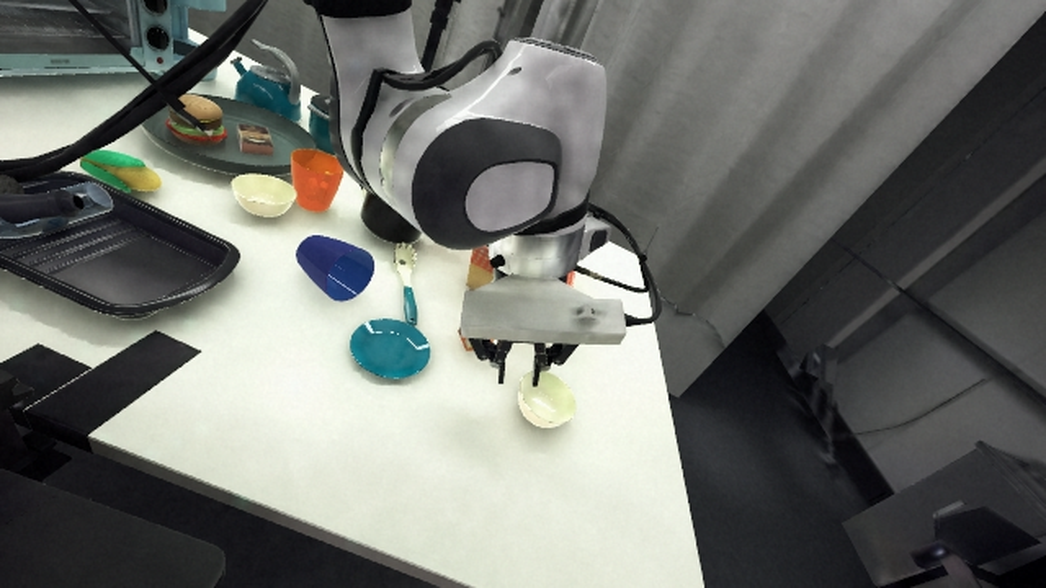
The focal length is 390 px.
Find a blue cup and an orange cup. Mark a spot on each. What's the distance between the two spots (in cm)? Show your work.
Blue cup: pixel (345, 275), depth ≈ 56.5 cm
Orange cup: pixel (319, 185), depth ≈ 61.8 cm
Difference across the image ≈ 15.8 cm
Depth difference = 61.8 - 56.5 = 5.3 cm
Straight-line distance = √(difference across the image² + depth difference²) = √(15.8² + 5.3²) = 16.7 cm
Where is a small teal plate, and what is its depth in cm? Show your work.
Position in the image: (371, 342)
Edges: (349, 348), (429, 348)
Size in the image = 429 - 349 = 80 px
Physical size ≈ 9.9 cm
Depth = focal length × physical size / size in the image = 390 × 9.9 / 80 = 48.3 cm
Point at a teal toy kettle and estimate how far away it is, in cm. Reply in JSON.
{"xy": [283, 102], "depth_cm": 81.1}
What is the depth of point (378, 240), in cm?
67.2
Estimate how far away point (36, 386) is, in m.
0.328
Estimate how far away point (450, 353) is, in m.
0.549
